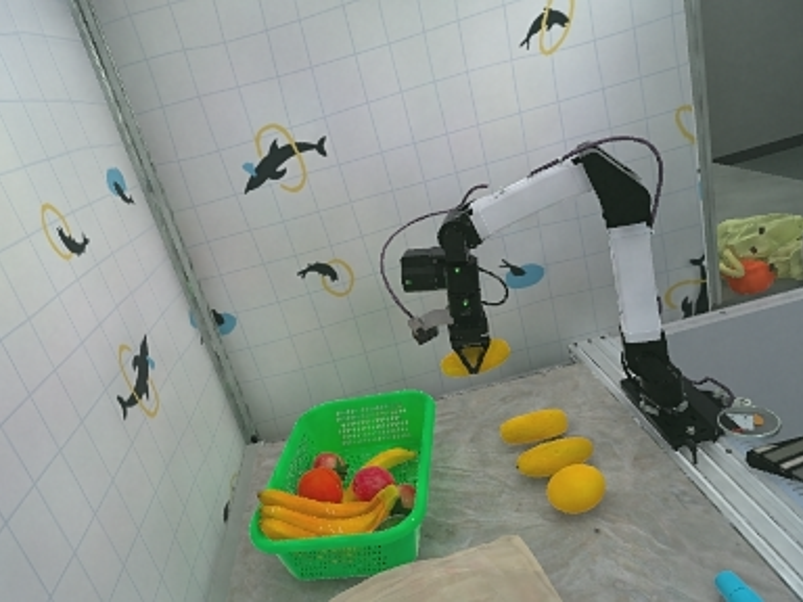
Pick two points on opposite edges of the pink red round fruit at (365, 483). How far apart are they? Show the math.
Actual size ≈ 6.3 cm
Edge pixels: (353, 493), (385, 470)
Apparent size = √((385 − 353)² + (493 − 470)²) = 39 px
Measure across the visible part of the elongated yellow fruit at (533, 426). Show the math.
Actual size ≈ 11.1 cm
Edge pixels: (502, 434), (566, 418)
Apparent size = √((566 − 502)² + (434 − 418)²) = 66 px
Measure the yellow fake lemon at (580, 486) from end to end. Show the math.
Actual size ≈ 8.3 cm
Edge pixels: (550, 502), (602, 476)
Apparent size = √((602 − 550)² + (502 − 476)²) = 58 px
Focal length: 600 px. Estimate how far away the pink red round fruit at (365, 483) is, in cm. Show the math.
Depth = focal length × actual size ÷ apparent size = 600 × 6.3 ÷ 39 = 96.9 cm
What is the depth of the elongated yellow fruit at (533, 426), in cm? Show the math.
Depth = focal length × actual size ÷ apparent size = 600 × 11.1 ÷ 66 = 100.9 cm
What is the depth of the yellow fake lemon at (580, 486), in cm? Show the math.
Depth = focal length × actual size ÷ apparent size = 600 × 8.3 ÷ 58 = 85.9 cm
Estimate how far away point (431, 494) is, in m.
0.99
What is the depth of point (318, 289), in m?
1.26
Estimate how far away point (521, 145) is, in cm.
117.4
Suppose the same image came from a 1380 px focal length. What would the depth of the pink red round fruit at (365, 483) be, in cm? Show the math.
Depth = focal length × actual size ÷ apparent size = 1380 × 6.3 ÷ 39 = 222.9 cm
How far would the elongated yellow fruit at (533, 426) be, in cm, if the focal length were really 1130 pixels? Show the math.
Depth = focal length × actual size ÷ apparent size = 1130 × 11.1 ÷ 66 = 190.0 cm
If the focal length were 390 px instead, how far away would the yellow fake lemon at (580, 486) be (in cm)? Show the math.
Depth = focal length × actual size ÷ apparent size = 390 × 8.3 ÷ 58 = 55.8 cm
